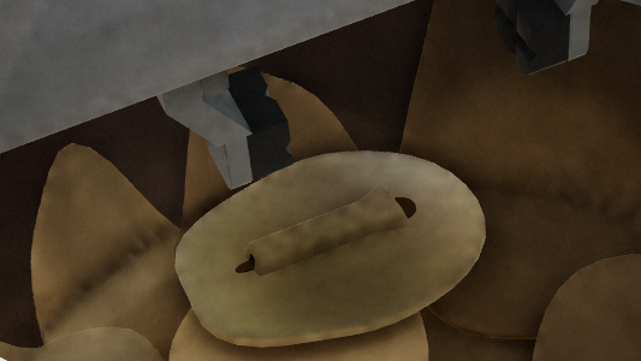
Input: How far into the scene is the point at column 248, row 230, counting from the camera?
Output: The point at column 248, row 230 sits about 480 mm away.
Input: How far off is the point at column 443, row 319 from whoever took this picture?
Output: Depth: 488 mm.
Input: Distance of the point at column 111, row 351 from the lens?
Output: Its depth is about 461 mm.
